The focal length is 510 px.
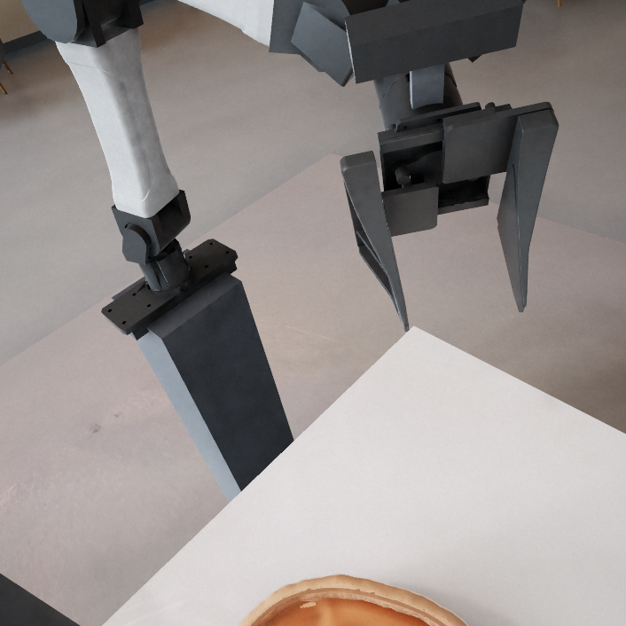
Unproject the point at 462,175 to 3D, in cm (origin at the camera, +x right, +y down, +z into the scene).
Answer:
(9.8, -9.0, 33.4)

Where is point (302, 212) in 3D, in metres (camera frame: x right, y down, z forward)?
(-0.045, -0.439, 2.233)

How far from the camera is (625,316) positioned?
5.074ft

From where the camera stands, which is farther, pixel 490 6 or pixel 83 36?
pixel 83 36

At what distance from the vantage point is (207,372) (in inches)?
30.17

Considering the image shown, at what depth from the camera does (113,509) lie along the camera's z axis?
4.447 ft

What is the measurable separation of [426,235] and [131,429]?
125.3 centimetres

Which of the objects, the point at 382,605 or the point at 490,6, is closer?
the point at 490,6

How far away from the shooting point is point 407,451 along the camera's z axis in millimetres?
506

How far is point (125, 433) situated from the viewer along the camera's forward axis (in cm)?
152.7

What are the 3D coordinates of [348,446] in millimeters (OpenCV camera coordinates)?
(35, 134, 520)

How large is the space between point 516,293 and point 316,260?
1646mm

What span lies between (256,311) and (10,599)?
3.797 feet

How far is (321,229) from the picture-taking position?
212.0cm

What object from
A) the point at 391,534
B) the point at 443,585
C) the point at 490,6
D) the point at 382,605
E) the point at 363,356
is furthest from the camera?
the point at 363,356

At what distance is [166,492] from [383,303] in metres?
0.892

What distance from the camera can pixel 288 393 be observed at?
1.538 metres

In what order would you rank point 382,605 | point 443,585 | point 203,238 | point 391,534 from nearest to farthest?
point 382,605, point 443,585, point 391,534, point 203,238

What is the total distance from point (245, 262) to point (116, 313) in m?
1.349

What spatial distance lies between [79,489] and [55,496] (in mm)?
66

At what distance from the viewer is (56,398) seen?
167.0 cm

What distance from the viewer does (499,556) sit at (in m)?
0.426
